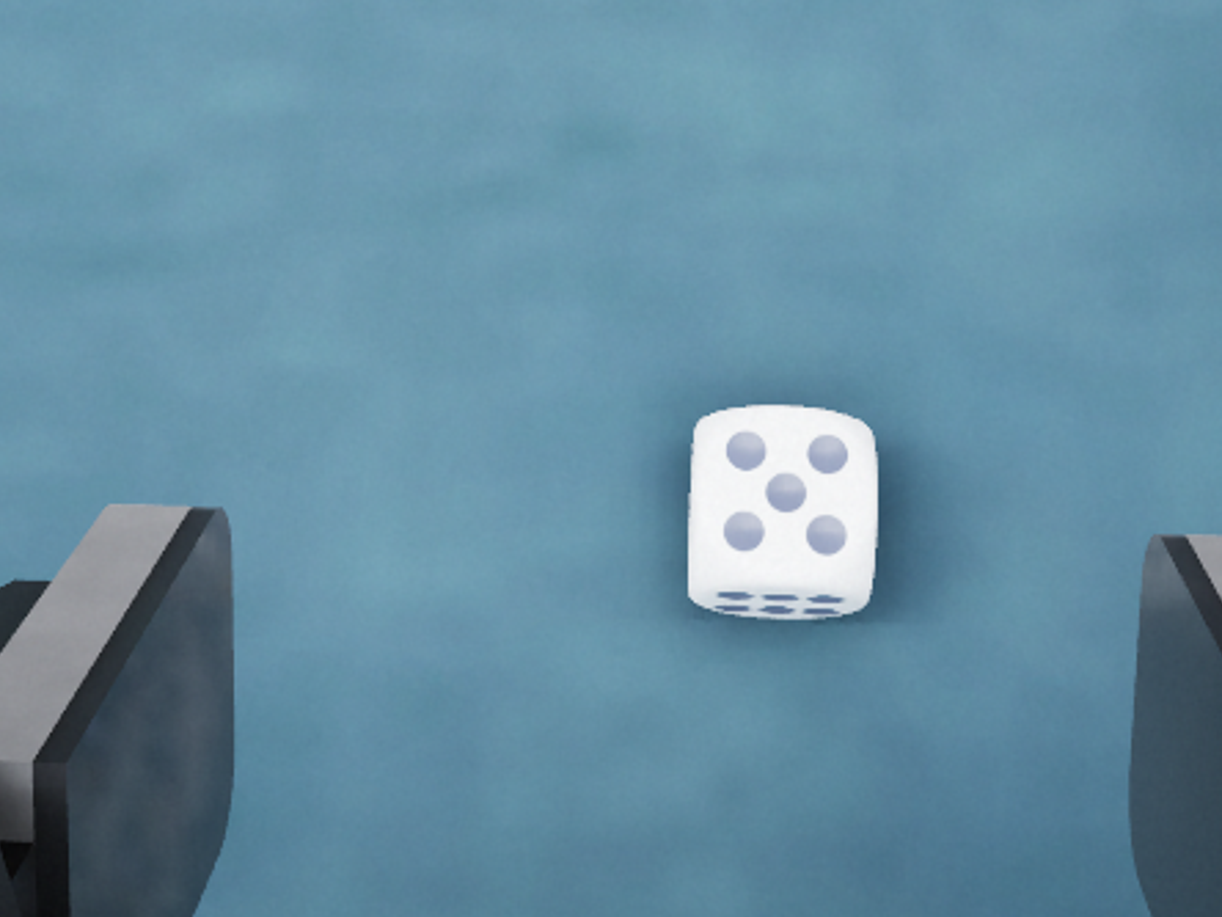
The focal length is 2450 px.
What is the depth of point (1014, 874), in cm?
23.4
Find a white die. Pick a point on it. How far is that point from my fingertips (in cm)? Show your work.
Where the fingertips would meet: at (681, 686), depth ~ 14.9 cm
White die: at (785, 486), depth ~ 23.0 cm
Ahead = object depth - fingertip depth = 23.0 - 14.9 = 8.1 cm
Right of the fingertips ~ 1.1 cm
Down from the fingertips ~ 0.1 cm
Total distance = sqrt(ahead**2 + right**2 + down**2) = sqrt(8.1**2 + 1.1**2 + 0.1**2) = 8.2 cm
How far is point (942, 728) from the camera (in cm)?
23.9
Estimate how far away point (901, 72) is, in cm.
26.5
